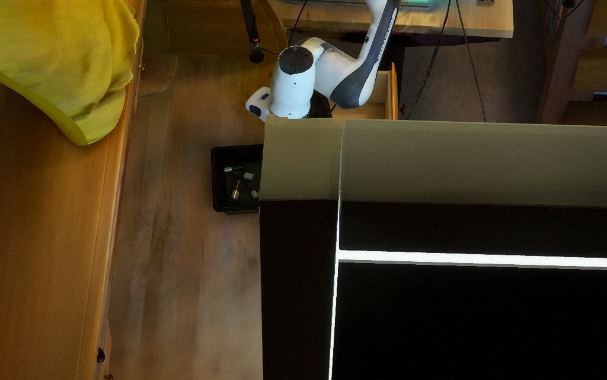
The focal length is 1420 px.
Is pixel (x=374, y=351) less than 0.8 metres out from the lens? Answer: no
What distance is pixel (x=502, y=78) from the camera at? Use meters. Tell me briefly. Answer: About 4.39 metres from the camera.
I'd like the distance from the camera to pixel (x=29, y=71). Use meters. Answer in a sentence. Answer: That's 2.51 metres.
